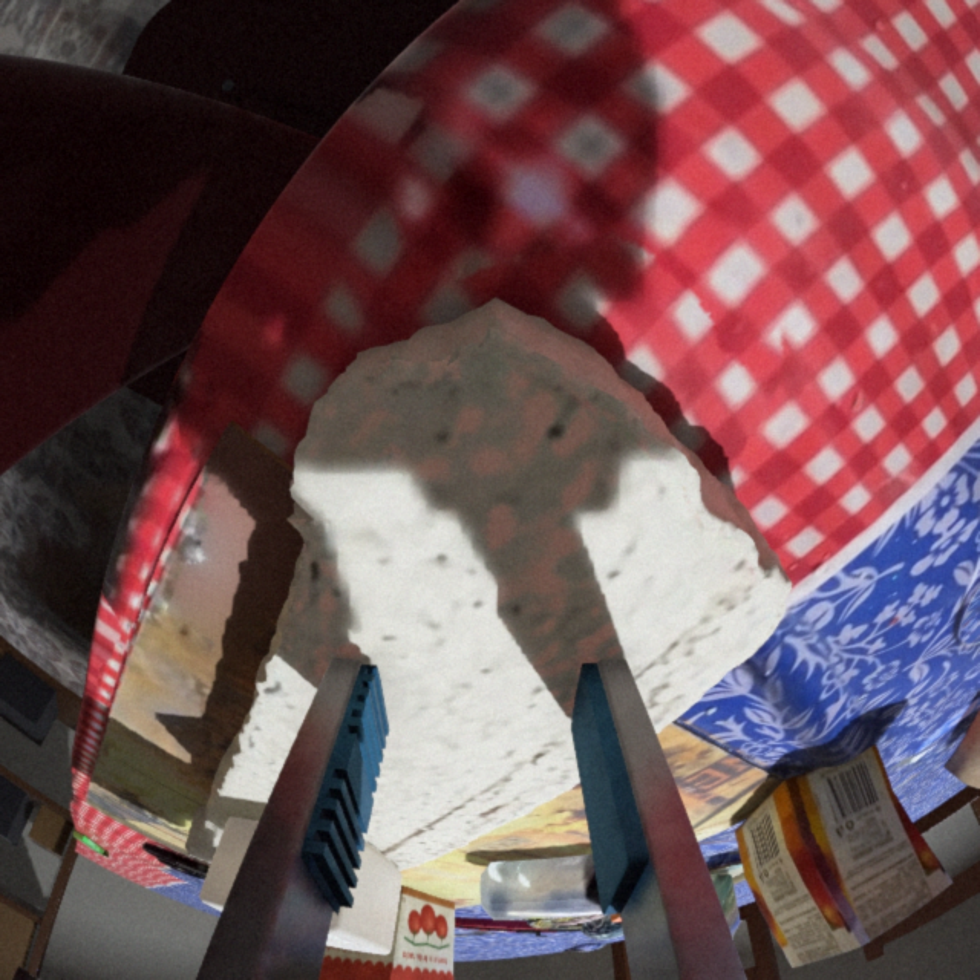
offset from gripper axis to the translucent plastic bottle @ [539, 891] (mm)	29 right, 200 down
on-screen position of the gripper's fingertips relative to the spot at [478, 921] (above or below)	above
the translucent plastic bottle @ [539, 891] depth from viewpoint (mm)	204
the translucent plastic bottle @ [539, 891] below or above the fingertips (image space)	below
